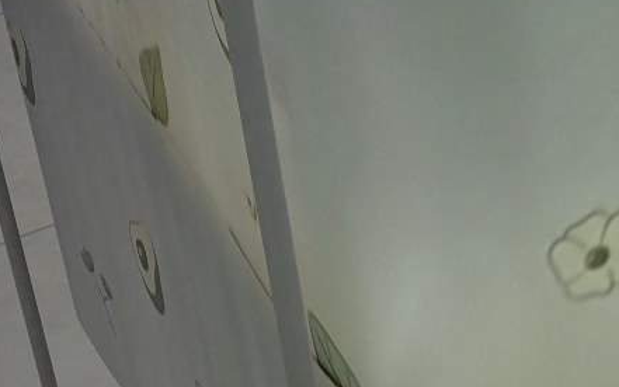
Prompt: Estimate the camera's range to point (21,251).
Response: 2.12 m.

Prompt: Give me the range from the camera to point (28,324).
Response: 2.17 m.

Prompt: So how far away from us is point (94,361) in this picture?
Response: 2.56 m.

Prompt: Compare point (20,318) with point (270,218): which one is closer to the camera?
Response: Point (270,218).

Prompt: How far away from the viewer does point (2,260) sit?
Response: 2.77 m.

